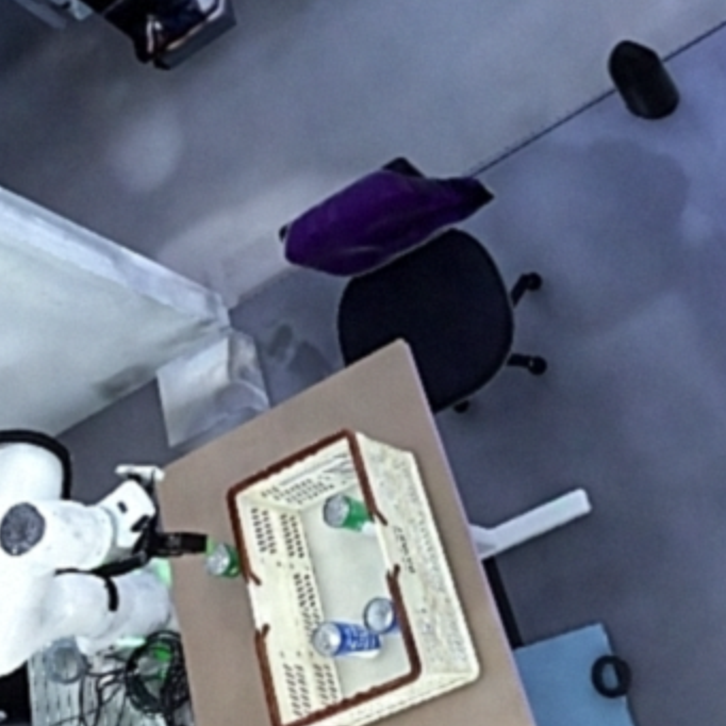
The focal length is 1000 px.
Operator: What's the distance to the cream shopping basket at pixel [416, 669] from the camera position, in m? Just the number.
Robot: 1.43
Operator: the depth at pixel [658, 543], in m? Just the number.
Robot: 2.37
Operator: I need to know: is pixel [231, 422] nearer the camera than pixel [644, 201] is?
Robot: No
Operator: What's the camera's distance to pixel [507, 171], in m? Just the number.
Robot: 2.84
Operator: Need to know if pixel [563, 43] is further from the camera than pixel [162, 710].
Robot: Yes
Operator: What depth would a depth sensor at the camera report for pixel [512, 386], in m? Just the number.
Robot: 2.66
